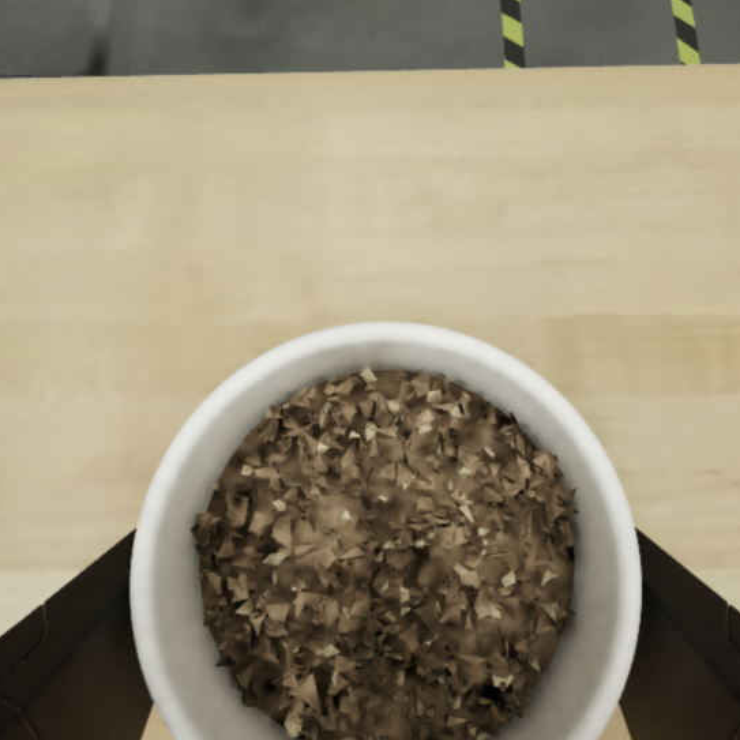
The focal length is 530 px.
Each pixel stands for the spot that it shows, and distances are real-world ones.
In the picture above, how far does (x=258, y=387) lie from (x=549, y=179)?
0.14m

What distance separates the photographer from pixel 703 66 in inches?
7.56

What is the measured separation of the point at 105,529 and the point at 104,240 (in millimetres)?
95

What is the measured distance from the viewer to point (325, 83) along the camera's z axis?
0.644 ft

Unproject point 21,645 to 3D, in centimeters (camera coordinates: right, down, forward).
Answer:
(-4.8, 3.8, 7.4)

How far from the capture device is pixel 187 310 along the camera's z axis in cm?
17.8

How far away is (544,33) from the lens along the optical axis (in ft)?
4.50

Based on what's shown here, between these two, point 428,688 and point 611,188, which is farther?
point 611,188

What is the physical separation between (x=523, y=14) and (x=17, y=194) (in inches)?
61.16

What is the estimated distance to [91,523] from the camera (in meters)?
0.16

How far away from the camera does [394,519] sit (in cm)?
9.5

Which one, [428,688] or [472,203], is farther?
[472,203]

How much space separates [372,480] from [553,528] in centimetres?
3.4

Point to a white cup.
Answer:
[474,633]

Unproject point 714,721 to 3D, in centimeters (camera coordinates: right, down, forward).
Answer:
(4.6, 4.7, 6.7)

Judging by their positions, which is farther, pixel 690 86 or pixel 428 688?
pixel 690 86

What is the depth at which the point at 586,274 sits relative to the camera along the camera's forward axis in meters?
0.17

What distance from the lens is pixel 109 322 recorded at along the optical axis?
17.9 centimetres
